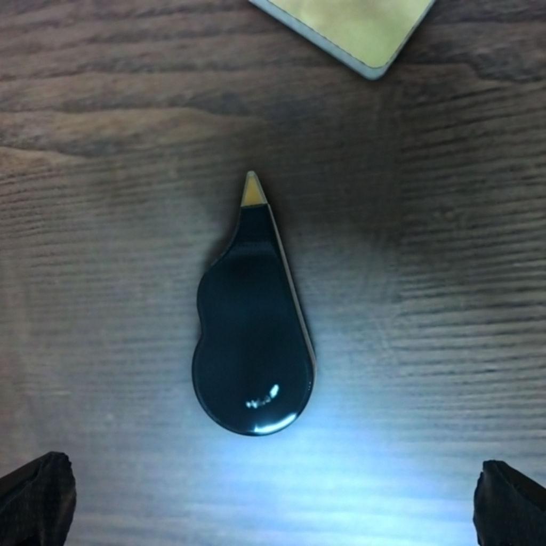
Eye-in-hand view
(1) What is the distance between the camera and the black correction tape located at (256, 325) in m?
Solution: 0.167
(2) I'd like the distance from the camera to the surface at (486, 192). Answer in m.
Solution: 0.167
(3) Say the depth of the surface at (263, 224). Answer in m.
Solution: 0.168
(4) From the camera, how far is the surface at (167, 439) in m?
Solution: 0.191
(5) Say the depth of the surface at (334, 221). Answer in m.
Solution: 0.177
